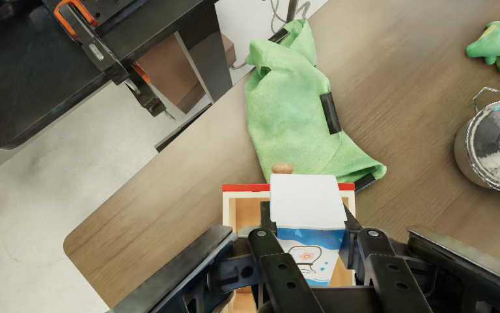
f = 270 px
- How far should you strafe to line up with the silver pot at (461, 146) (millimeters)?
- 211 mm right
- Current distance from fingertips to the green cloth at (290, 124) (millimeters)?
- 169 mm
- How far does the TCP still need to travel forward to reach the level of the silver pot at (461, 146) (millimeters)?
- 160 mm
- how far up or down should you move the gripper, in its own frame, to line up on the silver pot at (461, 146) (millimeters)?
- 11 mm up
